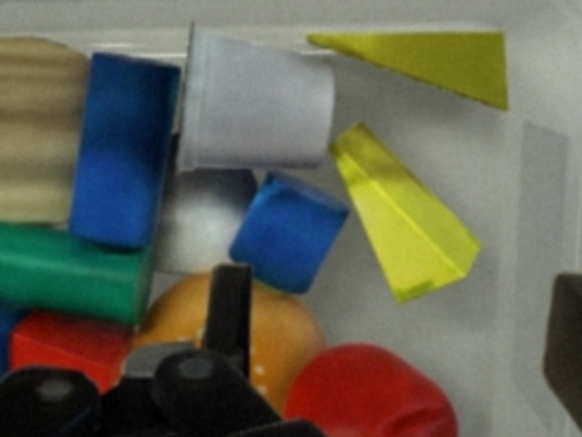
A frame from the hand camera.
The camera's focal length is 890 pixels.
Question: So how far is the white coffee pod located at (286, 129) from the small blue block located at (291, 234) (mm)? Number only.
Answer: 36

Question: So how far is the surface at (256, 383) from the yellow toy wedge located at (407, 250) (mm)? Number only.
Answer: 69

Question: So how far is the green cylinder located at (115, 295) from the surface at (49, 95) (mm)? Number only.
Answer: 70

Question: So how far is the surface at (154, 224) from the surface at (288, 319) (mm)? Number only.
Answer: 56

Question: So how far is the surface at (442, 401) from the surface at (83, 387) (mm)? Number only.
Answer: 195

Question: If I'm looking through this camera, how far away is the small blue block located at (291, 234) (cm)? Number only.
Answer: 28.3

